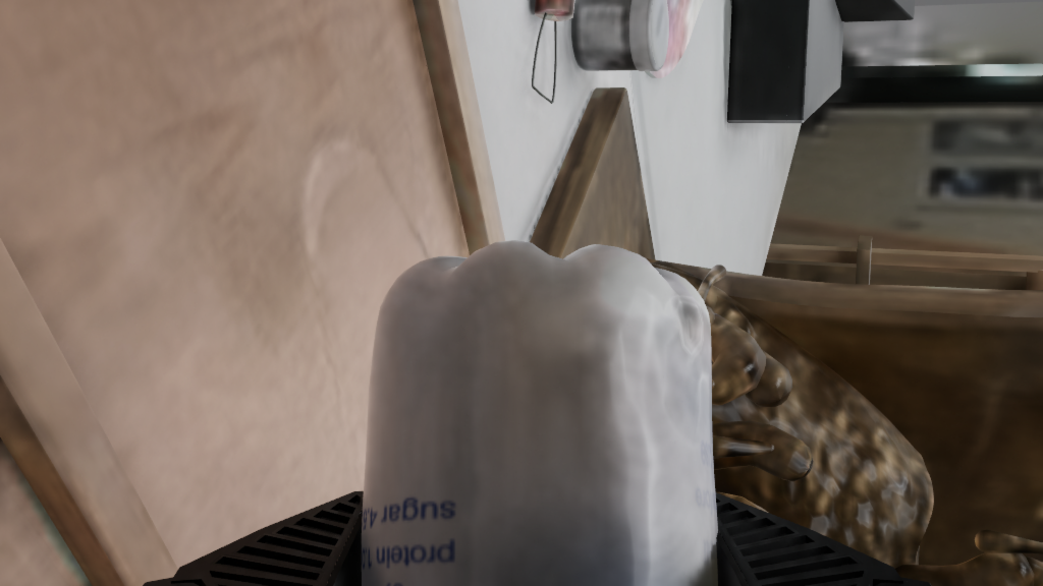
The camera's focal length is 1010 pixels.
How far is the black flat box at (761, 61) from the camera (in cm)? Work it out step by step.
Actual size ≈ 7.2 cm
Edges: (729, 60), (789, 62)
Apparent size = √((789 - 729)² + (62 - 60)²) = 60 px
Distance from the camera = focal length · actual size / apparent size = 1010 · 7.2 / 60 = 121.2 cm
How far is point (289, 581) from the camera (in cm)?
15.4
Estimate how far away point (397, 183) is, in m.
0.468
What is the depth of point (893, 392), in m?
0.773
